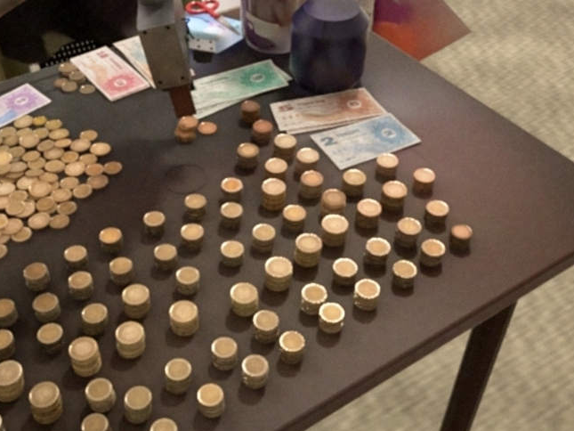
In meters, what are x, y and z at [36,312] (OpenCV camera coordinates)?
(-0.263, 0.101, 0.763)

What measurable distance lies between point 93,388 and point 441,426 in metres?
0.804

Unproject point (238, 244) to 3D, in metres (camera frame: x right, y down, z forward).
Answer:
(-0.056, 0.032, 0.838)

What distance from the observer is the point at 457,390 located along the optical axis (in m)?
1.235

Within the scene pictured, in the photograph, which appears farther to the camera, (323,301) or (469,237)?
(469,237)

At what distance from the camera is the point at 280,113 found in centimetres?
104.4

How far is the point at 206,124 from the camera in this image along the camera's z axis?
102.6 centimetres

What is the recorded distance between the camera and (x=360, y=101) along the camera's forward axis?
3.519ft

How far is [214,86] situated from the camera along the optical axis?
1090 mm

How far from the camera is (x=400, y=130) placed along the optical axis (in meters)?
1.030

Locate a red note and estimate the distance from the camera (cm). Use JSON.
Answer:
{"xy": [94, 67], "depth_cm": 111.9}

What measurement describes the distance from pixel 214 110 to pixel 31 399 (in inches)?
20.07

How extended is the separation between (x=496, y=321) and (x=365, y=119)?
345mm

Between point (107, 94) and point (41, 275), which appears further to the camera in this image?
point (107, 94)

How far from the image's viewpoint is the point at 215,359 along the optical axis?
73.5cm

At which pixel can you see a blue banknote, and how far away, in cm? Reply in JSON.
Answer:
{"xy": [338, 144], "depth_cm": 100.3}

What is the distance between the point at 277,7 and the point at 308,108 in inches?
6.84

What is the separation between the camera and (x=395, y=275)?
820 mm

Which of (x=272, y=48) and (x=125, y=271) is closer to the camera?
(x=125, y=271)

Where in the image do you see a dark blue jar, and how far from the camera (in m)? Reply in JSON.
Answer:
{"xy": [326, 19], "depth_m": 1.014}
